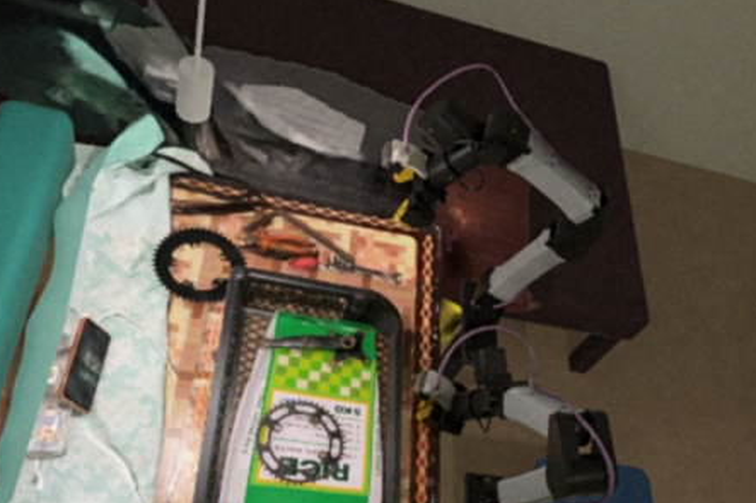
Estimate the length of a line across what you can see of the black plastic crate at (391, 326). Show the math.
Actual size ~ 35.6 cm
Edge pixels: (208, 402), (400, 426)
Apparent size = sqrt((400 - 208)**2 + (426 - 402)**2) = 193 px
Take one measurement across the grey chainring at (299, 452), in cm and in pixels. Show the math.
Actual size ~ 16.6 cm
Edge pixels: (299, 399), (299, 484)
Apparent size = 484 - 399 = 85 px
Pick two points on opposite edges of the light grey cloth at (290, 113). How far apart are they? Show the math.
Actual size ~ 32.7 cm
Edge pixels: (239, 96), (362, 138)
Apparent size = sqrt((362 - 239)**2 + (138 - 96)**2) = 130 px
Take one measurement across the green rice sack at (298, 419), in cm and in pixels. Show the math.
Actual size ~ 27.1 cm
Edge pixels: (237, 414), (380, 427)
Apparent size = sqrt((380 - 237)**2 + (427 - 414)**2) = 144 px
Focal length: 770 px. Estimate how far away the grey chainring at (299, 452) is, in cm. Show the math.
Distance = focal length * actual size / apparent size = 770 * 16.6 / 85 = 150.4 cm
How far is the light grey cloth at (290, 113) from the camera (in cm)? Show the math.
Distance = focal length * actual size / apparent size = 770 * 32.7 / 130 = 193.7 cm
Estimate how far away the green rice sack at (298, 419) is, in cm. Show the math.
Distance = focal length * actual size / apparent size = 770 * 27.1 / 144 = 144.9 cm
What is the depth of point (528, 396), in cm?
129.5
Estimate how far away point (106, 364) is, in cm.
140.7
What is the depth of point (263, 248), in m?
1.612
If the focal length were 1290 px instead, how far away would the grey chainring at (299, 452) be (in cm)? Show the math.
Distance = focal length * actual size / apparent size = 1290 * 16.6 / 85 = 251.9 cm
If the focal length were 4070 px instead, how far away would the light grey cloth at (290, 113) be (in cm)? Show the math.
Distance = focal length * actual size / apparent size = 4070 * 32.7 / 130 = 1023.8 cm
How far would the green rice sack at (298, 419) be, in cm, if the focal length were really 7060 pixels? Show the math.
Distance = focal length * actual size / apparent size = 7060 * 27.1 / 144 = 1328.7 cm
